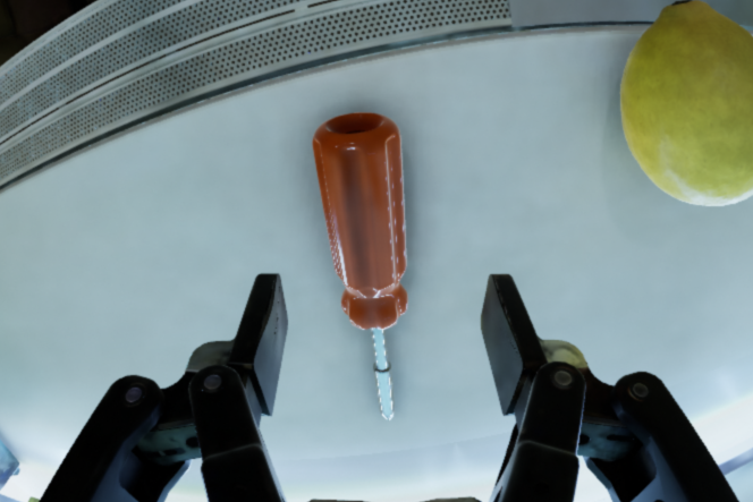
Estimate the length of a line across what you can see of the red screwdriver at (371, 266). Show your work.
Actual span ≈ 2.9 cm
Edge pixels: (335, 272), (407, 261)
Span in pixels = √((407 − 335)² + (272 − 261)²) = 73 px
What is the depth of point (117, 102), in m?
0.299
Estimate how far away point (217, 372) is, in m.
0.083
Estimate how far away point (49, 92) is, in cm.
28.6
